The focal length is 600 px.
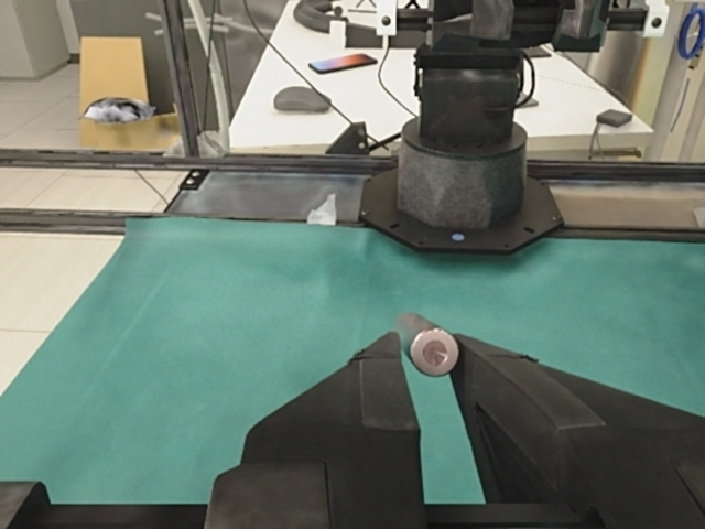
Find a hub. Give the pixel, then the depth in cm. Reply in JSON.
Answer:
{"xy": [618, 119], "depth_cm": 93.0}

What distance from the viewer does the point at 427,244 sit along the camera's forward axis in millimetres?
561

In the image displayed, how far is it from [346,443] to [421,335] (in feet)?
0.208

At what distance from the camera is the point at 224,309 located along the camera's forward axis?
1.745 feet

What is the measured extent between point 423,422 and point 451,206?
0.229 m

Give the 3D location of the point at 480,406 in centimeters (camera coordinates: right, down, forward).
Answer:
(2.8, 3.1, 13.4)

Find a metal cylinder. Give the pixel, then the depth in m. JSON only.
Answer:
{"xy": [424, 352], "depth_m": 0.145}

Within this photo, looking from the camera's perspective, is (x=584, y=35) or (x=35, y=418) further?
(x=35, y=418)

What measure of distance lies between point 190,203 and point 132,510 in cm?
65.3

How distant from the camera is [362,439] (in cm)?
8.5

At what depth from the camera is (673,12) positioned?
1605 millimetres

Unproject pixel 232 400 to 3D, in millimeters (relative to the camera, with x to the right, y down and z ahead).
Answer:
(-87, 99, 439)

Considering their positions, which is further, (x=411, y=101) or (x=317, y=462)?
(x=411, y=101)

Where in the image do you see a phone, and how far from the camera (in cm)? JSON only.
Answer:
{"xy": [361, 61], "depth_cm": 125.3}

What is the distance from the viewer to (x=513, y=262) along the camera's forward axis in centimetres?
58.7

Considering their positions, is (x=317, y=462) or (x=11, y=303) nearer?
(x=317, y=462)

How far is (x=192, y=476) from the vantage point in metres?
0.384

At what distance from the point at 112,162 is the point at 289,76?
1.670 ft

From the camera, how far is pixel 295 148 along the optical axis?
901 millimetres

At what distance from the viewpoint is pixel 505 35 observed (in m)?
0.254
